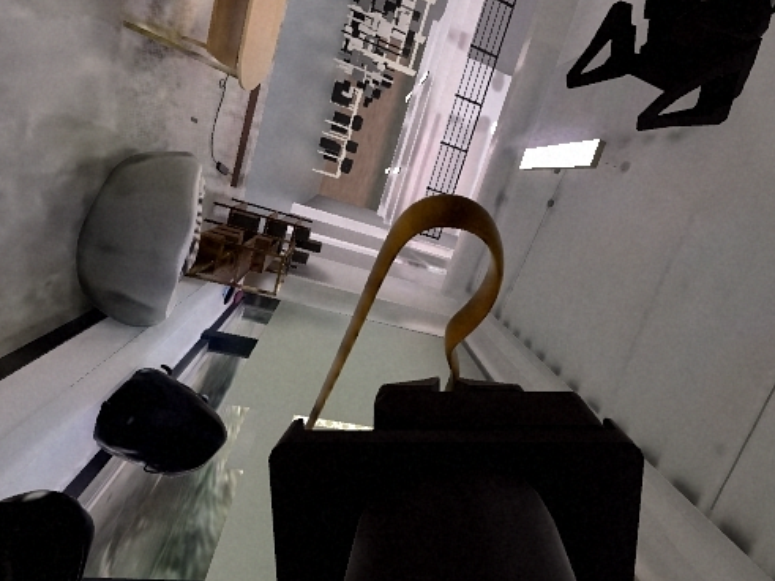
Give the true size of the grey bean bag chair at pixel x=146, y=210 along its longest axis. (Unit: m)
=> roughly 0.815 metres
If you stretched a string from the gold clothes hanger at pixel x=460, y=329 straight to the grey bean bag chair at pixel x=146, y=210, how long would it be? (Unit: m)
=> roughly 1.997 metres
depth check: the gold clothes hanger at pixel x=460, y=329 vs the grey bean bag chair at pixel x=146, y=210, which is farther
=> the grey bean bag chair
